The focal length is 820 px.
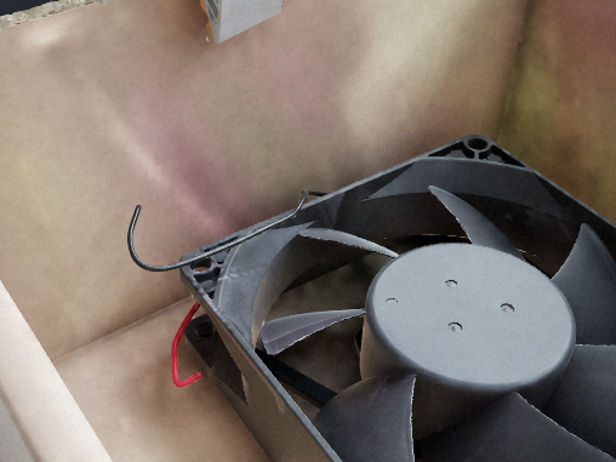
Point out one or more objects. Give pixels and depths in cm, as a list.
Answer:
- black cooling fan (583,355): 16.3 cm

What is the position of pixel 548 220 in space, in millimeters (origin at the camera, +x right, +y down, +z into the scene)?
(59, -3, 202)

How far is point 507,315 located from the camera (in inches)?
6.59

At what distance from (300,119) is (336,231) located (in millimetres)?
28

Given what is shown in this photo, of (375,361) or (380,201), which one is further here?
(380,201)

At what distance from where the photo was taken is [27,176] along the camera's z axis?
15.7 centimetres

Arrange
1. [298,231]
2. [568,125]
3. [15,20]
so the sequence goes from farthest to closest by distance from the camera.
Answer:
[568,125]
[298,231]
[15,20]

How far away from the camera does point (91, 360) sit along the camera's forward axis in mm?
188

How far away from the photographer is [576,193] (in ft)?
0.77

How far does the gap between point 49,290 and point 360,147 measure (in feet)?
0.29

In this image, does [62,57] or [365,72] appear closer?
[62,57]

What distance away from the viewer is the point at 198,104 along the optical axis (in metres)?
0.17

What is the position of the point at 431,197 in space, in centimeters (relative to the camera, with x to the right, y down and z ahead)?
(3.1, -0.9, 20.8)

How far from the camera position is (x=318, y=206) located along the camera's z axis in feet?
0.64

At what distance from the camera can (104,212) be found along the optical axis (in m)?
0.17

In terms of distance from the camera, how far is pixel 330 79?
0.19 metres

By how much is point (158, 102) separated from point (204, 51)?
14 millimetres

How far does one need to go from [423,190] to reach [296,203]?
32mm
